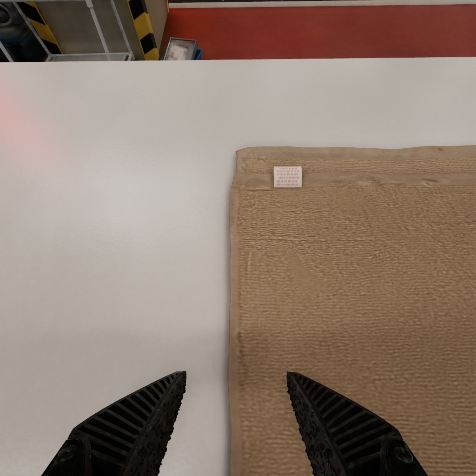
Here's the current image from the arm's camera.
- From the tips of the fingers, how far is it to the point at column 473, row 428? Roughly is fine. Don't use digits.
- fifteen centimetres
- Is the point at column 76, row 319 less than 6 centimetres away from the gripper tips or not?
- nope
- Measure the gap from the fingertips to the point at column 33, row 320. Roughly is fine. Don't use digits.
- seventeen centimetres
